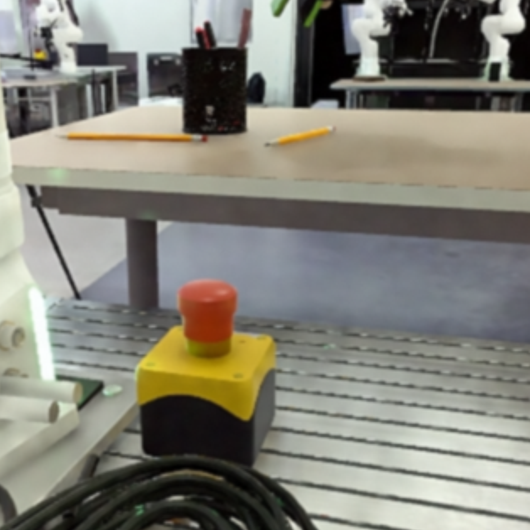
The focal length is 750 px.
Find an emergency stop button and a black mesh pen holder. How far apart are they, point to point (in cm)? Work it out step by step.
Emergency stop button: at (233, 383), depth ≈ 43.7 cm
Black mesh pen holder: at (191, 88), depth ≈ 90.4 cm
Difference across the image ≈ 31.0 cm
Depth difference = 90.4 − 43.7 = 46.7 cm
Total distance = √(difference across the image² + depth difference²) = √(31.0² + 46.7²) = 56.1 cm
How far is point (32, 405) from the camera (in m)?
0.392
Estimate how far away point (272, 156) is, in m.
0.761
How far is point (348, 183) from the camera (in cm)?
63.4
